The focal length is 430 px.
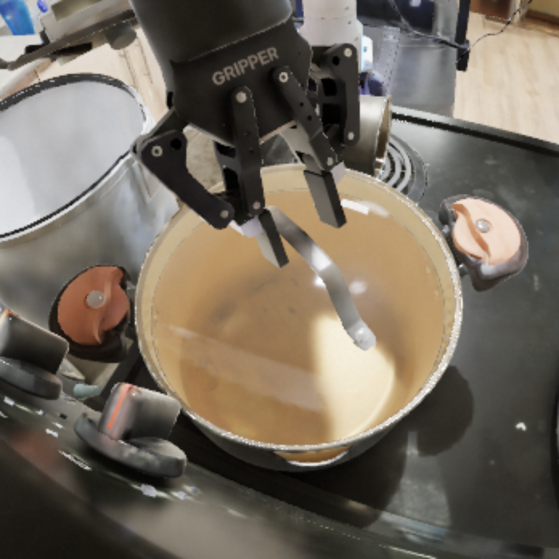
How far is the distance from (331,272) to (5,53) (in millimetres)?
1300

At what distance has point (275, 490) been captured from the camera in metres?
0.342

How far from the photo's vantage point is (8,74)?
2.913 feet

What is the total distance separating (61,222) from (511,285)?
46.4 cm

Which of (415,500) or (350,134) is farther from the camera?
(415,500)

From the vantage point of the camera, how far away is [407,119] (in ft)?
1.960

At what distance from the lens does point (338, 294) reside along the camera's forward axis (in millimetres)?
244

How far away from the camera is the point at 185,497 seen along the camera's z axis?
0.499 ft

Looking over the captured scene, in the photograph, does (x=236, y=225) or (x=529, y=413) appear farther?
(x=529, y=413)

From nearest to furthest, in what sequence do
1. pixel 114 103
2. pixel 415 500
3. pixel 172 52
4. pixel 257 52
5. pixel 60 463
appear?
pixel 60 463 < pixel 172 52 < pixel 257 52 < pixel 415 500 < pixel 114 103

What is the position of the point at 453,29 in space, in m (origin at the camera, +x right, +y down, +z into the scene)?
(0.533, -0.676, 1.023)

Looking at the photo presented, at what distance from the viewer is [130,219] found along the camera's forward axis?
38.4cm

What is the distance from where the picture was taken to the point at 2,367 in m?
0.162

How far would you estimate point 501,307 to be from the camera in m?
0.433

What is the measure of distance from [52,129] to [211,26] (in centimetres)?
45.0

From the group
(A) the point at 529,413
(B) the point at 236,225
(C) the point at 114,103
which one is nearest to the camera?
(B) the point at 236,225

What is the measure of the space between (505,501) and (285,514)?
26.7cm

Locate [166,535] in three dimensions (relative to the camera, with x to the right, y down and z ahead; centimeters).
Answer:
(-2.9, 7.6, 10.8)

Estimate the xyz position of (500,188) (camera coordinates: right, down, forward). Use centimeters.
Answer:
(30.0, -10.6, 52.0)

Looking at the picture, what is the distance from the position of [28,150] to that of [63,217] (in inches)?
10.77

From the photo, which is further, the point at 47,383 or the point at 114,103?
the point at 114,103

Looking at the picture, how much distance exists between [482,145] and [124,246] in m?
0.507

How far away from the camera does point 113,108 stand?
0.477 m
